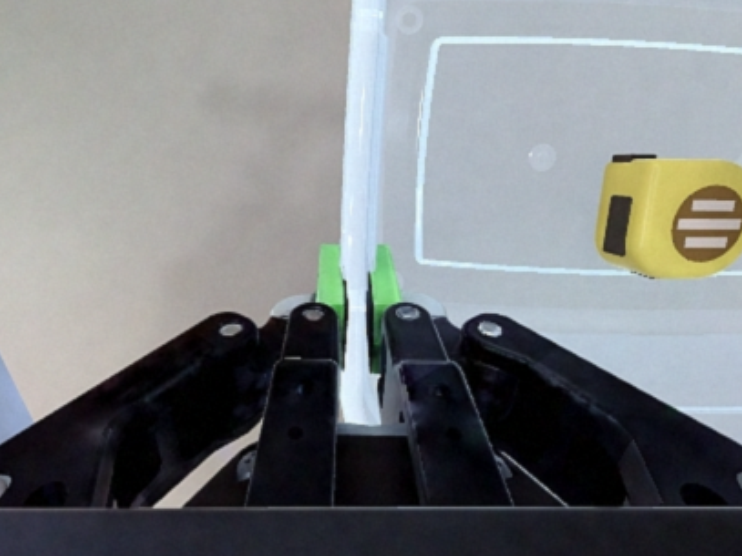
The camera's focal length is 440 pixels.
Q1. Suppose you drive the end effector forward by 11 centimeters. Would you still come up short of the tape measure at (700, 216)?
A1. no

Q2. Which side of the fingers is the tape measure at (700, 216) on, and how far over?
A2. From here, 160 millimeters to the right.

